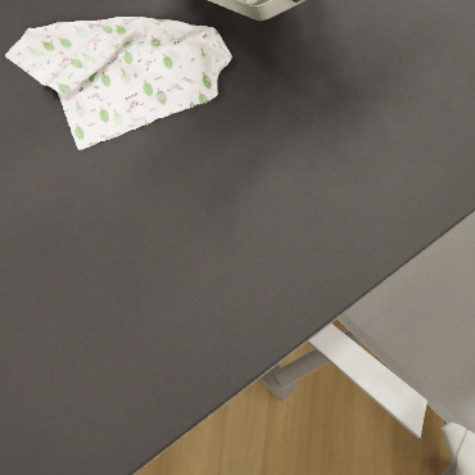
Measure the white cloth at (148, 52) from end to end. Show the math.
Real span ~ 22.8 cm
Edges: (54, 89), (214, 28)
Span in pixels = sqrt((214 - 54)**2 + (89 - 28)**2) = 171 px
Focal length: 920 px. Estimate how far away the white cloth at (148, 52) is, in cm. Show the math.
Distance = focal length * real span / span in pixels = 920 * 22.8 / 171 = 122.7 cm
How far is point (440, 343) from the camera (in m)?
1.326
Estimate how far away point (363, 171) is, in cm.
113.4
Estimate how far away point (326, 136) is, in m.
1.160
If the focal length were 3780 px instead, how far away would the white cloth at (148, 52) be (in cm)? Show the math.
Distance = focal length * real span / span in pixels = 3780 * 22.8 / 171 = 504.0 cm
